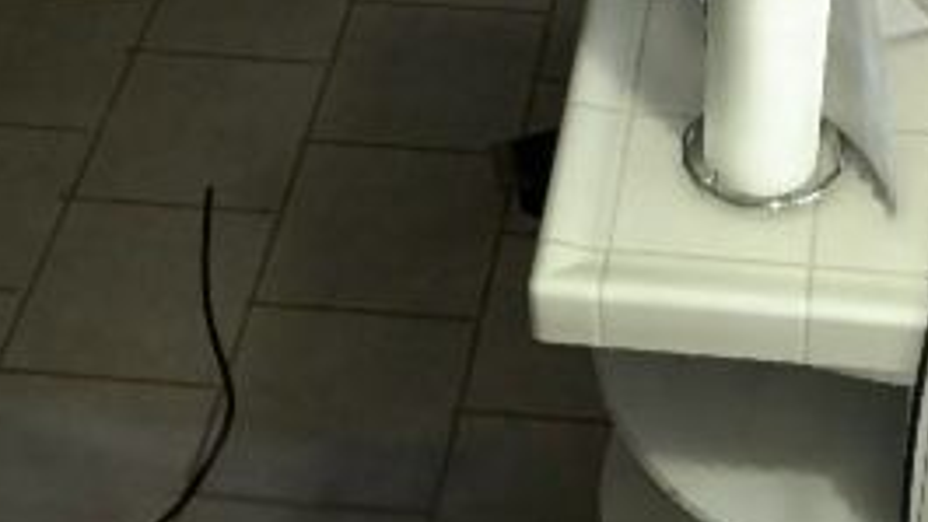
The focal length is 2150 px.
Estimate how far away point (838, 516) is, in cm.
182.3
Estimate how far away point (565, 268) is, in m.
1.612
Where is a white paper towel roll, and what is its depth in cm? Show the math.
Position in the image: (800, 54)
Opposite edges: (707, 26), (878, 26)
Span in pixels = 878 - 707 = 171 px
Actual span ≈ 13.0 cm
Depth = focal length * actual span / span in pixels = 2150 * 13.0 / 171 = 163.5 cm
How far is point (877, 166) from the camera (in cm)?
167.9
